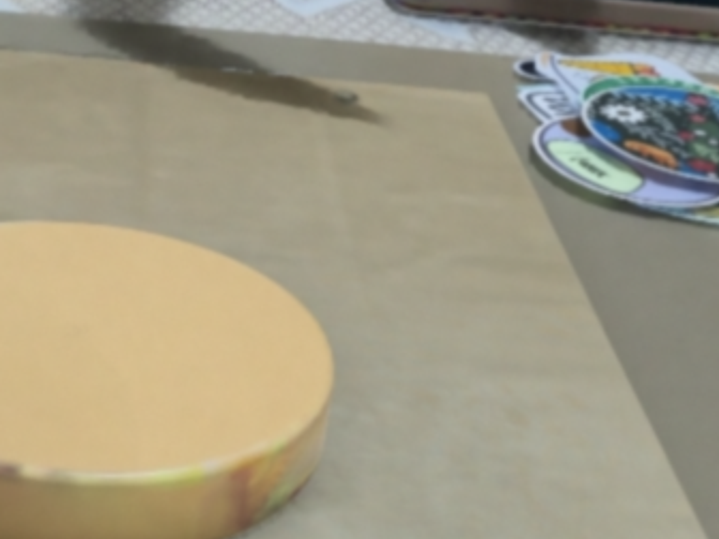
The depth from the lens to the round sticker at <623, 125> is 48.0 cm.
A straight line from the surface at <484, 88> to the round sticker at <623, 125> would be 5.2 cm long.
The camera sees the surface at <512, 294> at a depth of 39.6 cm.
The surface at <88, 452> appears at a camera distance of 28.2 cm.
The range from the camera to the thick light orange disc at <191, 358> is 31.4 cm.
